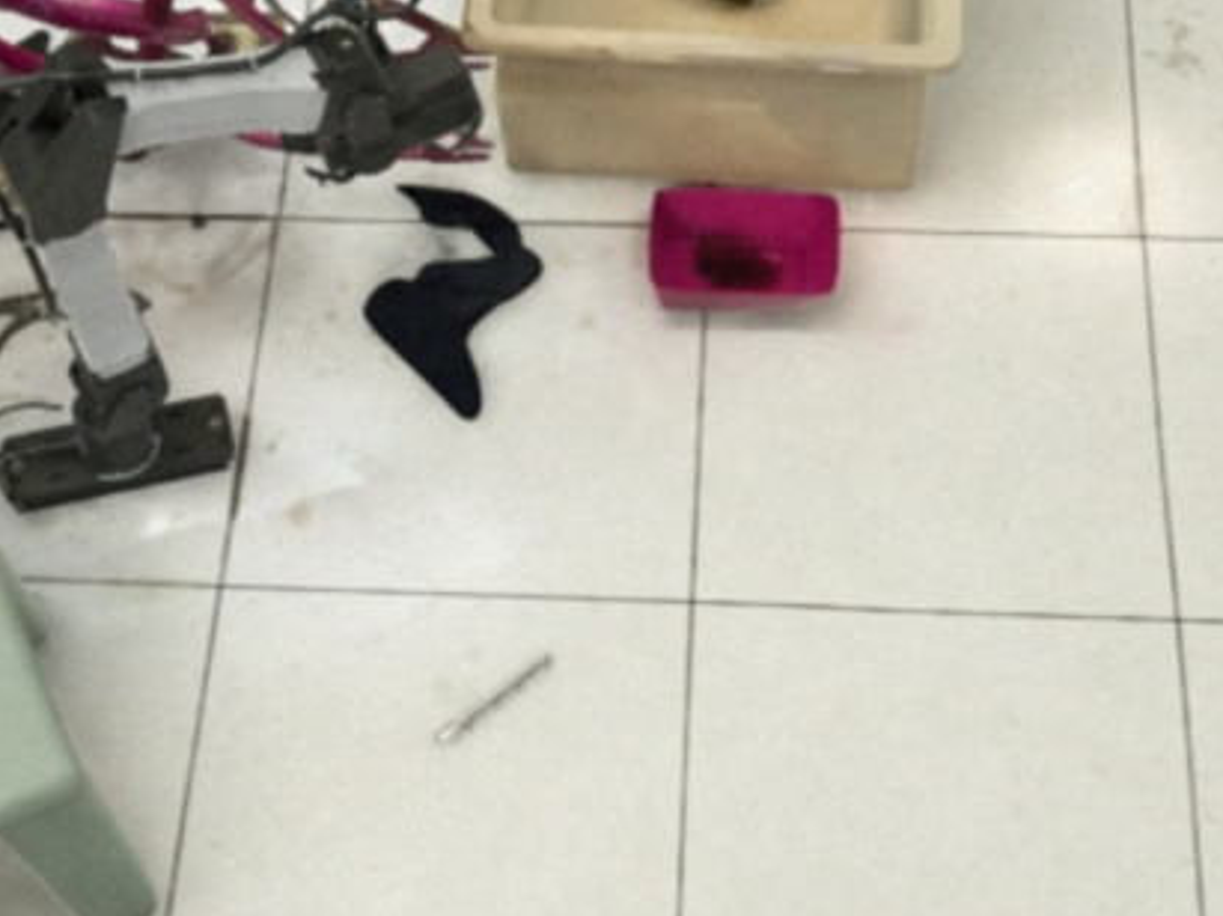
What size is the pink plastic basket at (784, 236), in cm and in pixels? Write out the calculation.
True span ≈ 17.2 cm
Edges: (649, 249), (839, 249)
Span in the image = 839 - 649 = 190 px
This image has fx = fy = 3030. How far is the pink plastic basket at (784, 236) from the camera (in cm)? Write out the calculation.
Distance = focal length * true span / span in the image = 3030 * 17.2 / 190 = 274.3 cm
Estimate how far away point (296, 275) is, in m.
2.793
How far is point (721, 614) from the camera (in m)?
2.545
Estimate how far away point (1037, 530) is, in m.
2.586
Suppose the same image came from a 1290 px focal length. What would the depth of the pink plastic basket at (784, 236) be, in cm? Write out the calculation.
Distance = focal length * true span / span in the image = 1290 * 17.2 / 190 = 116.8 cm
